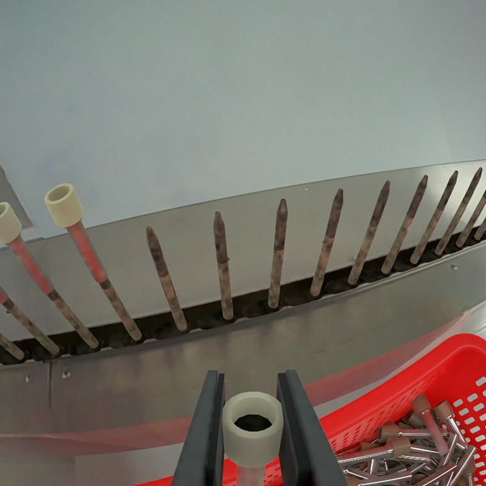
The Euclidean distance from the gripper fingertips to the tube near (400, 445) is 26.6 cm.
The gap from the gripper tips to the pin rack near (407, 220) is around 26.8 cm.
